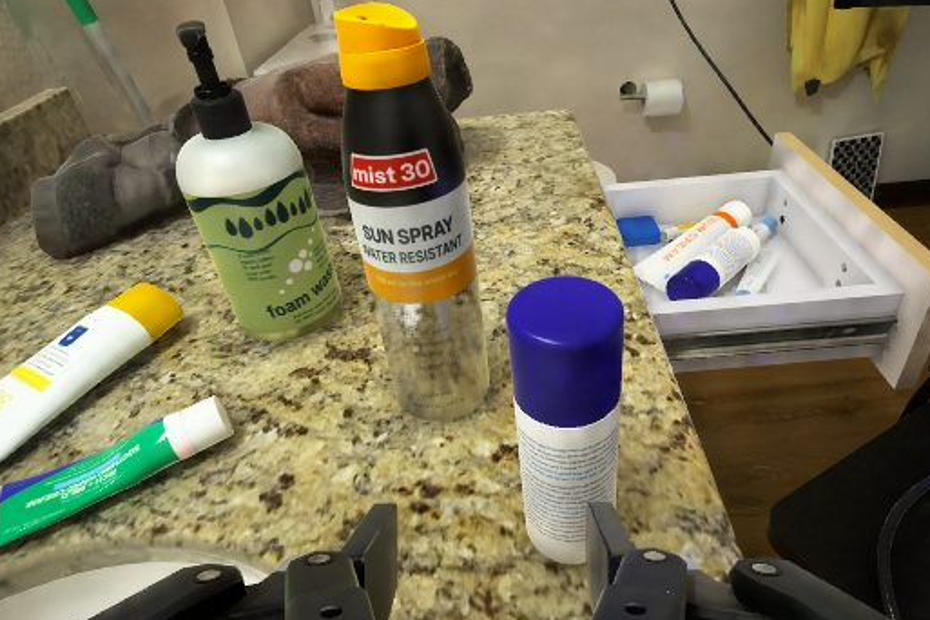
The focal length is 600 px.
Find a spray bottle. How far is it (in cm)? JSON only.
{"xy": [434, 372], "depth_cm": 29.0}
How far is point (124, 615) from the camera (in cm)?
9.2
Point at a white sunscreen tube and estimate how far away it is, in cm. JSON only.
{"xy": [58, 381], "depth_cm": 33.2}
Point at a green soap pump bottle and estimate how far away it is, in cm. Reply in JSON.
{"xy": [247, 236], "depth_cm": 33.0}
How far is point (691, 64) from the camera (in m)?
1.76
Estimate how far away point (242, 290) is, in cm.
35.3
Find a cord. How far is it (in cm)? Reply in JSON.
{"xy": [885, 550], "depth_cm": 33.2}
